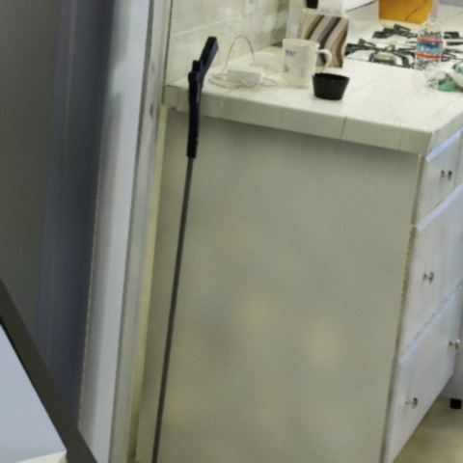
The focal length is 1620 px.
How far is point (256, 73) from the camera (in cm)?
368.5
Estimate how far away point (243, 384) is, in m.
3.73
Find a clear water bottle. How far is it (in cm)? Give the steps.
Pixel: (429, 55)
Endpoints: (423, 95), (433, 13)
Size in the image = sqrt((433 - 423)^2 + (95 - 13)^2) = 83 px
Actual size ≈ 19.6 cm
Depth = focal length * actual size / size in the image = 1620 * 19.6 / 83 = 382.6 cm
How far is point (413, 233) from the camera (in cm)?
352.9
